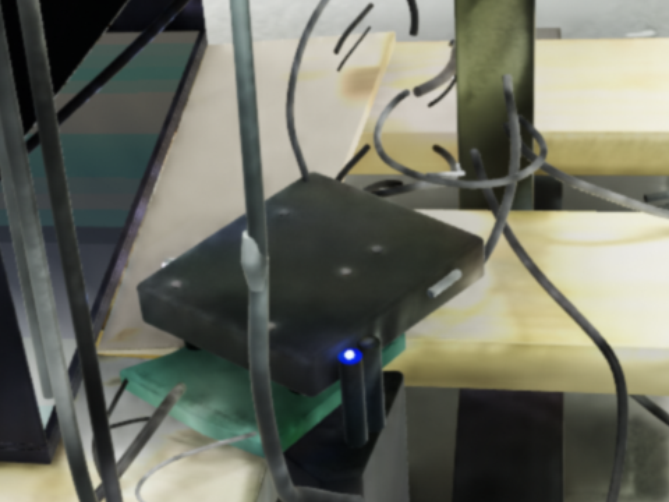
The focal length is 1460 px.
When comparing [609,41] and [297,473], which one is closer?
[297,473]

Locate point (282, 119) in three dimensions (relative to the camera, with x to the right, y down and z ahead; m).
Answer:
(-0.039, -0.098, 1.084)

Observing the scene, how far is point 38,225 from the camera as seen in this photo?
0.64m

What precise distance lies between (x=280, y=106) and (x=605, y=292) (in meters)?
0.31

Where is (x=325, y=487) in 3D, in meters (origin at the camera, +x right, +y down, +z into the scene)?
(-0.005, 0.129, 0.802)

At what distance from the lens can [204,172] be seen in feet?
3.41

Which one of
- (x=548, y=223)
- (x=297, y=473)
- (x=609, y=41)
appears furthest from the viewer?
(x=609, y=41)

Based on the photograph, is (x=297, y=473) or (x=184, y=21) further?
(x=184, y=21)

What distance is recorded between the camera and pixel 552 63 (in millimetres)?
1137

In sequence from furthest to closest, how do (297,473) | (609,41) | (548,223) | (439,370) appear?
1. (609,41)
2. (548,223)
3. (439,370)
4. (297,473)

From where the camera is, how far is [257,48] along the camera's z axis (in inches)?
46.52

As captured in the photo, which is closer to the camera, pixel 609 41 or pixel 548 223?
pixel 548 223

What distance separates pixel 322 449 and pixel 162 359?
0.375 ft

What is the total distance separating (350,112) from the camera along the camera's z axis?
1078 mm

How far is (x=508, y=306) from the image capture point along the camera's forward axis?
902 millimetres

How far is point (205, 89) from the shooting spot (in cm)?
113.7

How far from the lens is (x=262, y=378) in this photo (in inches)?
25.51

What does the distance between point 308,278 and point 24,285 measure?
209 mm

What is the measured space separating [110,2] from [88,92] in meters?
0.06

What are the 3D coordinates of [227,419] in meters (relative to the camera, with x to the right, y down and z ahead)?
(-0.059, 0.094, 0.816)

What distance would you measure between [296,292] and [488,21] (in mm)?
219

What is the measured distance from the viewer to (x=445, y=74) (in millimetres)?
1094

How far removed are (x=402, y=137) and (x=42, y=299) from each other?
0.47 meters
